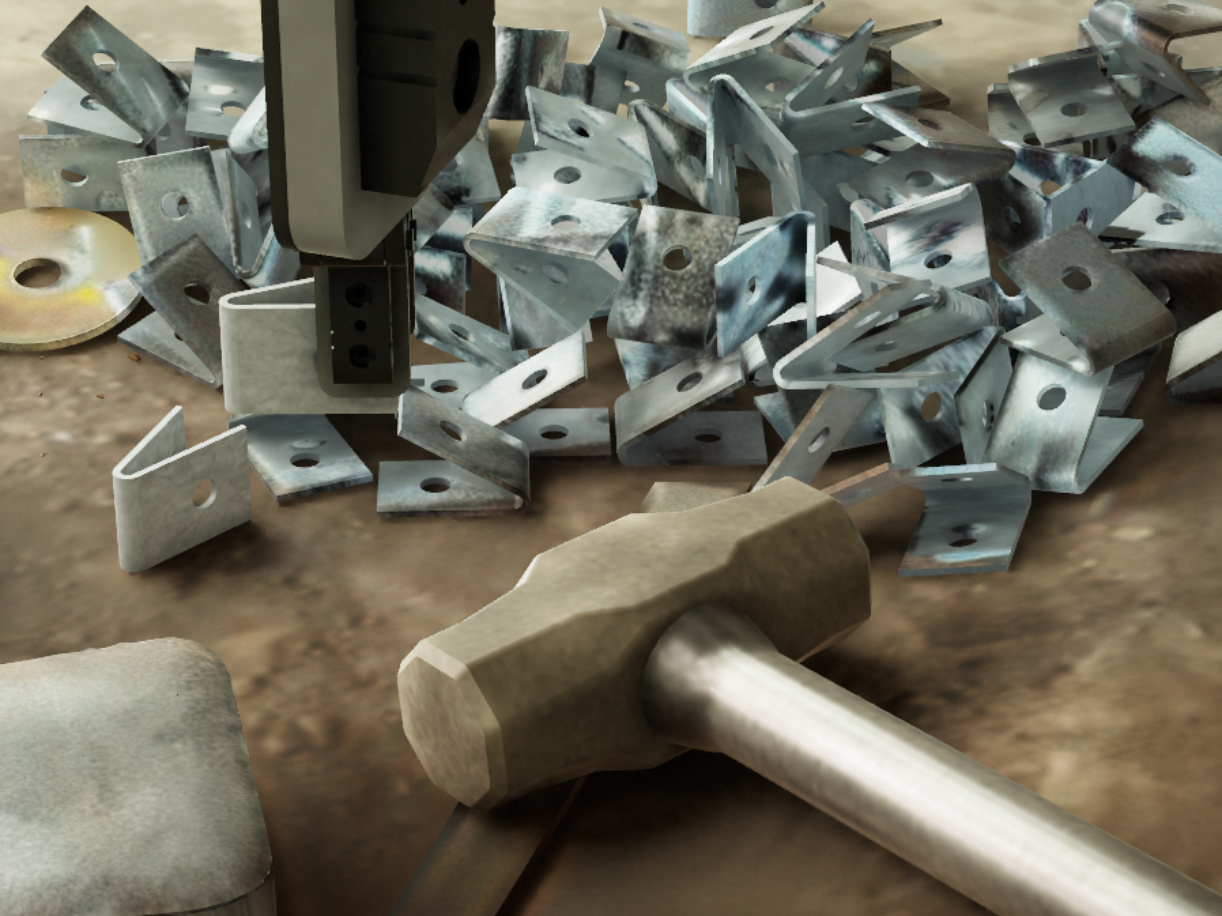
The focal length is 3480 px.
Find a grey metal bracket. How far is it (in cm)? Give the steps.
Pixel: (146, 489)
Opposite edges: (177, 405), (185, 549)
Span in pixels = sqrt((185 - 177)^2 + (549 - 405)^2) = 144 px
Actual span ≈ 4.1 cm
Distance = focal length * actual span / span in pixels = 3480 * 4.1 / 144 = 99.1 cm
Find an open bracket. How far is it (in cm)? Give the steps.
Pixel: (1082, 316)
Opposite edges: (1000, 341), (1133, 274)
Span in pixels = sqrt((1133 - 1000)^2 + (341 - 274)^2) = 149 px
Actual span ≈ 4.1 cm
Distance = focal length * actual span / span in pixels = 3480 * 4.1 / 149 = 95.8 cm
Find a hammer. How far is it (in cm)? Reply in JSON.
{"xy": [543, 705], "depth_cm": 80.2}
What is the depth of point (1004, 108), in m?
1.127
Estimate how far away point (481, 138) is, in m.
1.083
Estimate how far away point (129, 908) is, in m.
0.729
